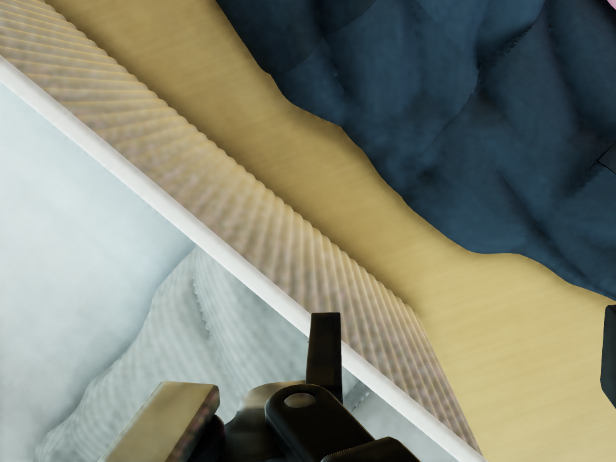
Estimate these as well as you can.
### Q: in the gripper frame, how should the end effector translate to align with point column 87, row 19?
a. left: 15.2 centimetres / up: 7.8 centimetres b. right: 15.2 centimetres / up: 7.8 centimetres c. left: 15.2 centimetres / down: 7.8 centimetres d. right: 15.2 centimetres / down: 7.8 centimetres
a

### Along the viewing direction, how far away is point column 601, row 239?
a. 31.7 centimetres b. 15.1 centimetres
a

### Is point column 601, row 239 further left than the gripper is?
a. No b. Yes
a

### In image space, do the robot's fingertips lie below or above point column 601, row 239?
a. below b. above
a

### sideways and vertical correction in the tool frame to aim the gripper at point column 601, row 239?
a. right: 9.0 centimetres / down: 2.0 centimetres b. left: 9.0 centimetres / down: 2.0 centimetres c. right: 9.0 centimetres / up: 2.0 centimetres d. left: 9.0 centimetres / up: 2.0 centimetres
a

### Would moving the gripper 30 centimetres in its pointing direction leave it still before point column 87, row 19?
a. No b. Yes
a

